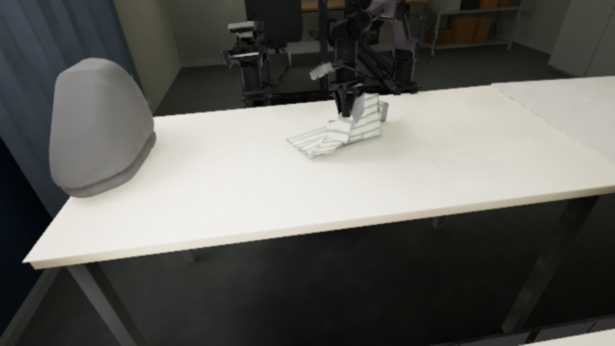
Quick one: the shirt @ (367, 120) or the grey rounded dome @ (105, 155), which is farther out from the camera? the shirt
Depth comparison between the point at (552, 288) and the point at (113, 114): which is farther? the point at (552, 288)
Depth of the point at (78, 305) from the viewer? 56.9 inches
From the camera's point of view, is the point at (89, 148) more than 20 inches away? yep
